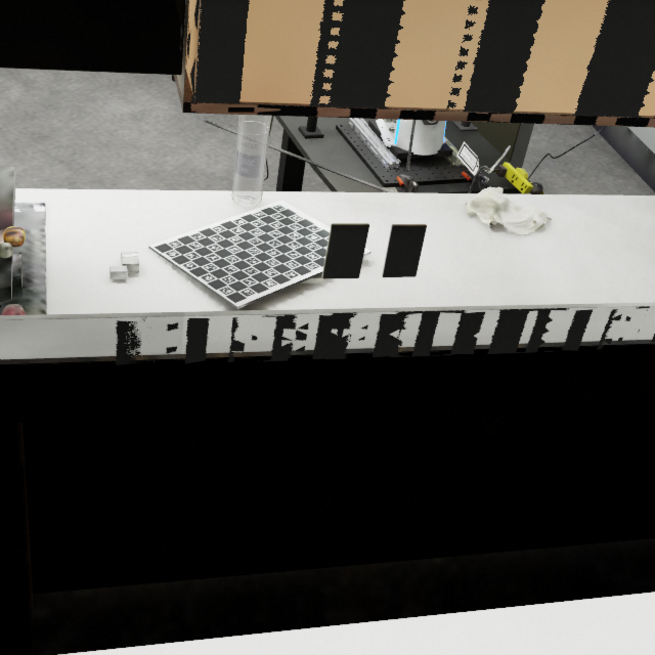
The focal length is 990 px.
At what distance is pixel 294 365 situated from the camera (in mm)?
1931

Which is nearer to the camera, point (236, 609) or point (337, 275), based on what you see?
point (337, 275)

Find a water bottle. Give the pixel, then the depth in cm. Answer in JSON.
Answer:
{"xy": [250, 130], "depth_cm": 220.0}

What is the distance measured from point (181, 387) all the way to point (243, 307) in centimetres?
21.5

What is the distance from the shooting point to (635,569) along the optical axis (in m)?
2.75

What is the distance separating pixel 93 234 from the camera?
2140 mm

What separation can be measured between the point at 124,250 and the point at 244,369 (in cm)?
41.7

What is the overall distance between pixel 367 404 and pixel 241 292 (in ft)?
1.14

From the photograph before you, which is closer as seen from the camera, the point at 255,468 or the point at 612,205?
the point at 255,468

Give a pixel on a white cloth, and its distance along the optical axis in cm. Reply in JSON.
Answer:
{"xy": [498, 212], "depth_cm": 243.7}

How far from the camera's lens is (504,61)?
1.61 m

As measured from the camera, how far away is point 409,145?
2.60 metres

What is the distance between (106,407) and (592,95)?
1048 mm

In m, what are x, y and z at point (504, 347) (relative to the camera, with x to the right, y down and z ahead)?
(0.357, 0.040, 2.005)

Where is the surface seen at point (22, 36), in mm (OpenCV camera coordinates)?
(-437, -416, 1419)

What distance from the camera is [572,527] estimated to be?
2731 mm

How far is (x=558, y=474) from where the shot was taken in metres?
2.58

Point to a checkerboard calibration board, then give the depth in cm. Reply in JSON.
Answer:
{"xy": [251, 258], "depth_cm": 211.9}

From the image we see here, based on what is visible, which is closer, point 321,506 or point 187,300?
point 187,300

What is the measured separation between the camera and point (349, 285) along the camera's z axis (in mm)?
2120
